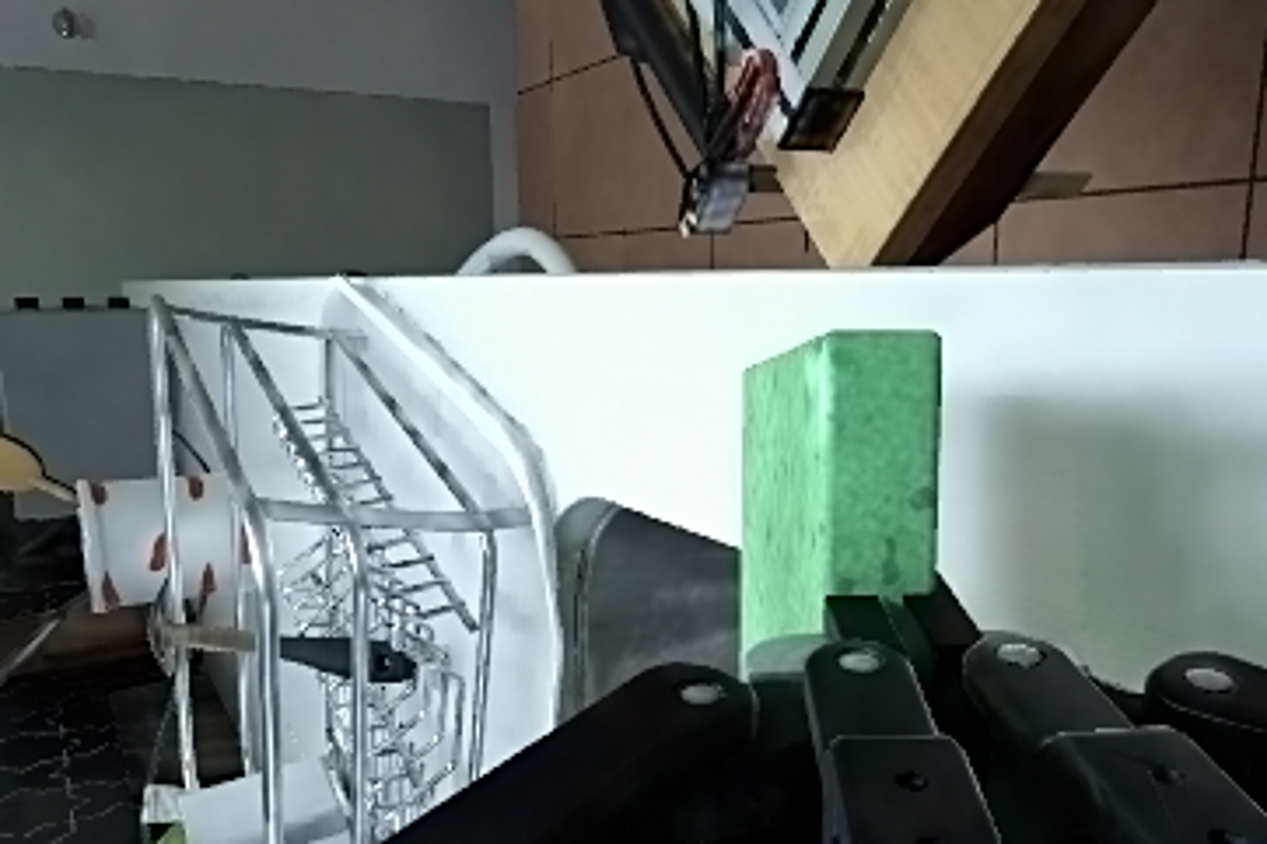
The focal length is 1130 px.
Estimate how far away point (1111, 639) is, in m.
0.25
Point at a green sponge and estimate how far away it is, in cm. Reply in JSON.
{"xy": [845, 481], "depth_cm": 14.5}
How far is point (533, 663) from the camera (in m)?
0.54
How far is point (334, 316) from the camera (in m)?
0.75
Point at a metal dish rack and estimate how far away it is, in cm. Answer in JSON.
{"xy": [362, 520], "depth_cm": 47.9}
